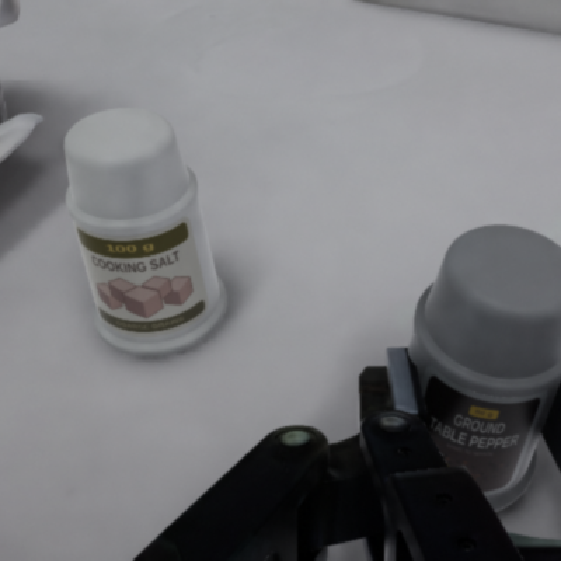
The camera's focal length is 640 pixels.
The white shaker at (147, 230) relative to the end effector axis, up/down, as seen from the wrist camera? (Unit: centimetres)
=> Up: 3.7 centimeters.
Please say if the white shaker at (147, 230) is on the left or right of the tool.
=> Left.
Looking down the gripper's axis, how far ahead of the tips is the white shaker at (147, 230)? (Unit: centimetres)
=> 2.2 centimeters.
